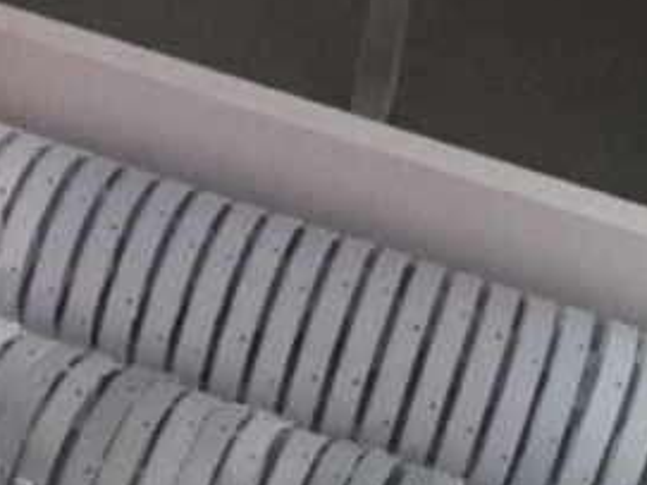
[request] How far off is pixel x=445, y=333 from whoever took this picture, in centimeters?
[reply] about 76 cm
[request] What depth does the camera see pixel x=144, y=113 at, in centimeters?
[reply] about 82 cm
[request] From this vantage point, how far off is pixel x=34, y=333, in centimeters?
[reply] about 78 cm
